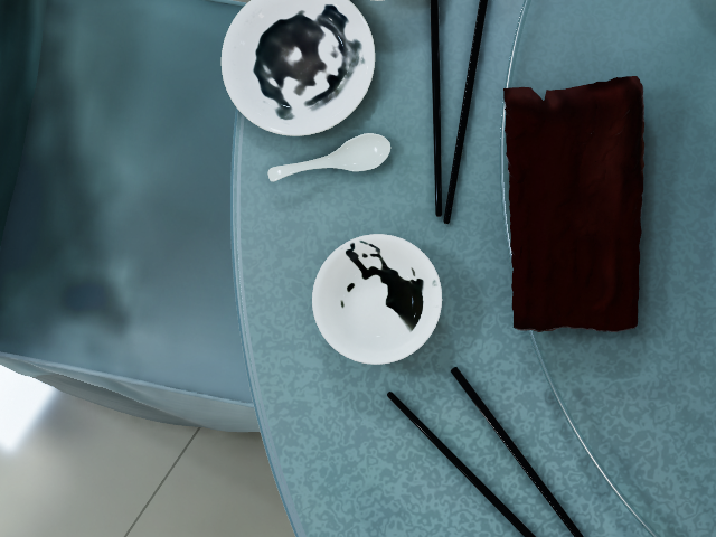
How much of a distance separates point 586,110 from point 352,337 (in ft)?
0.964

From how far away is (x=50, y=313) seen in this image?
2956 millimetres

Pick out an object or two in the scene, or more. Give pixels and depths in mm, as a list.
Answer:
- black chopstick (461, 141): 2591 mm
- white bowl (373, 317): 2582 mm
- white plate (327, 68): 2620 mm
- dark red slab (576, 196): 2532 mm
- white spoon (369, 147): 2605 mm

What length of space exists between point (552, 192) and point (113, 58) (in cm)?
64.5

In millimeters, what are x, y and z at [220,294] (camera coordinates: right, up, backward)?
(-141, -27, -2931)

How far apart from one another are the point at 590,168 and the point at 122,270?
2.047ft

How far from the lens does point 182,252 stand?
294.3 cm

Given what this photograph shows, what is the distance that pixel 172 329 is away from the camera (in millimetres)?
2934

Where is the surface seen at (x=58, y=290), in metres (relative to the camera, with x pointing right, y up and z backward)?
(-0.312, -0.023, -2.958)

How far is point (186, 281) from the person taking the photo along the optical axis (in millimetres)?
2939

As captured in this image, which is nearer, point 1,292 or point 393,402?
point 393,402

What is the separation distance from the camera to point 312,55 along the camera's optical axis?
2.623 metres

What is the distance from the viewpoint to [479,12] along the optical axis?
2.602m

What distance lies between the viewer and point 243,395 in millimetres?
2924

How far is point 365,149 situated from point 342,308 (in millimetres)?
149

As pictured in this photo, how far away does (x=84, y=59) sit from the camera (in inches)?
117.66

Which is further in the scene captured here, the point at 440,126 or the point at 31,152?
the point at 31,152
